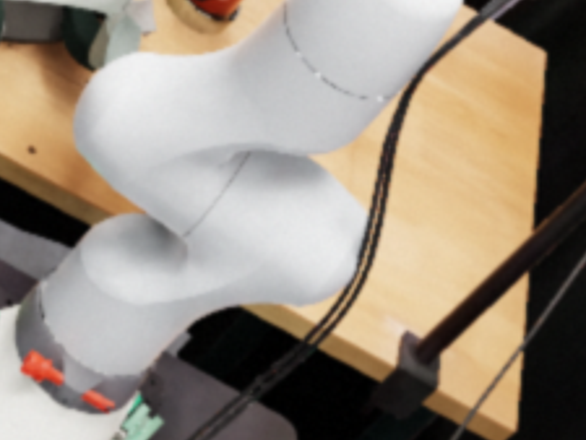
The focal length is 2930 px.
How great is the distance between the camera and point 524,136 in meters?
3.211

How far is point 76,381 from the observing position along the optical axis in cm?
236.5

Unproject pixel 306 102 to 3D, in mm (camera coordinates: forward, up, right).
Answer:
(2145, 86, 9)

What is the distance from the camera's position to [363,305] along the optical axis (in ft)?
9.463

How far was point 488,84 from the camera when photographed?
3.233 meters

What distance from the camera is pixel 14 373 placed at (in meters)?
2.384

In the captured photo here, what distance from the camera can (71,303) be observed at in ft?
7.715

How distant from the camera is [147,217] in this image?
7.794 ft

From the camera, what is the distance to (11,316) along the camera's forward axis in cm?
242.6

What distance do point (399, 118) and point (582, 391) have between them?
1.000 meters

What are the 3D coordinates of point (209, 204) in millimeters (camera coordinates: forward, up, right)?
(2246, 12, -64)

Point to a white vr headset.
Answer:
(22, 16)
